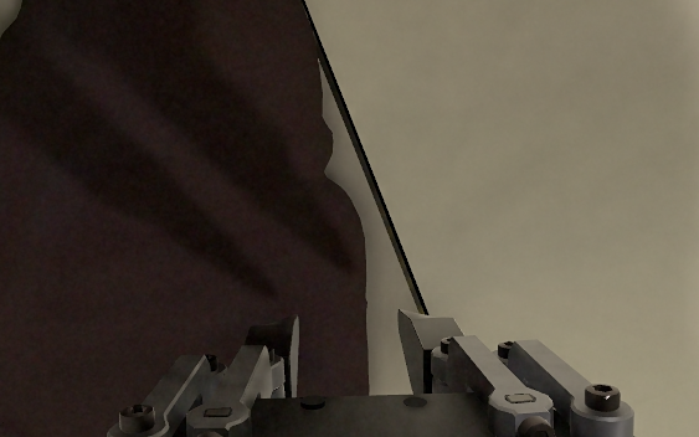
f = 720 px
What's the range from the camera to the surface at <211, 226>?
Answer: 229mm
depth from camera for the surface at <333, 207>
Answer: 234mm
Give the depth of the surface at <509, 51> relative to the camera.
Answer: 221mm
Does the gap between the lens and the surface at <488, 230> exceed 100mm? Answer yes or no.
Answer: yes
Not the pixel distance, the real one: how far is the surface at <226, 160> from the surface at <211, 226>?
Answer: 22mm
How far does the surface at <479, 210> lie from the point of view of this shot?
Answer: 238mm
